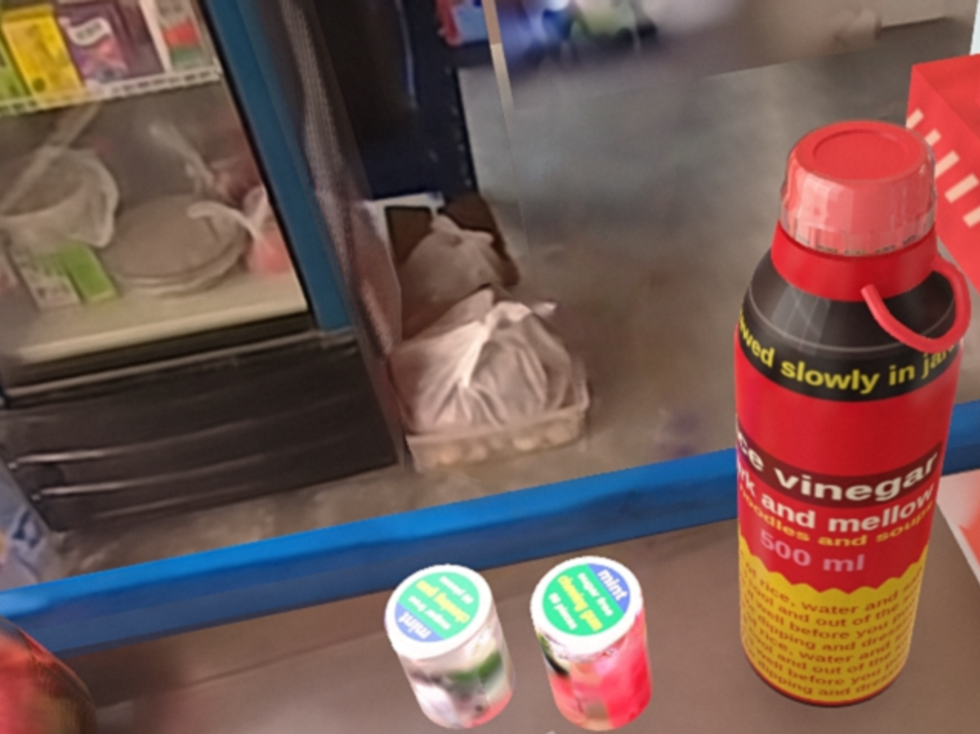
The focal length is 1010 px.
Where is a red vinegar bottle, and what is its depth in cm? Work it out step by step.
Position in the image: (827, 521)
Edge pixels: (735, 438), (939, 476)
Apparent size = sqrt((939 - 735)^2 + (476 - 438)^2) = 208 px
True size ≈ 8.0 cm
Distance = focal length * true size / apparent size = 1010 * 8.0 / 208 = 38.8 cm
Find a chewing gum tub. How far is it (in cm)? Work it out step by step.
Position in the image: (455, 684)
Edge pixels: (424, 569), (477, 725)
Apparent size = sqrt((477 - 424)^2 + (725 - 569)^2) = 165 px
True size ≈ 8.3 cm
Distance = focal length * true size / apparent size = 1010 * 8.3 / 165 = 50.8 cm
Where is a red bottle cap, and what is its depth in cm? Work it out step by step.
Position in the image: (885, 152)
Edge pixels: (802, 151), (919, 151)
Apparent size = 919 - 802 = 117 px
True size ≈ 3.7 cm
Distance = focal length * true size / apparent size = 1010 * 3.7 / 117 = 31.9 cm
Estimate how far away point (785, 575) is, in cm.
43.0
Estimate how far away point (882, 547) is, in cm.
40.7
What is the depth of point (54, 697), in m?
0.484
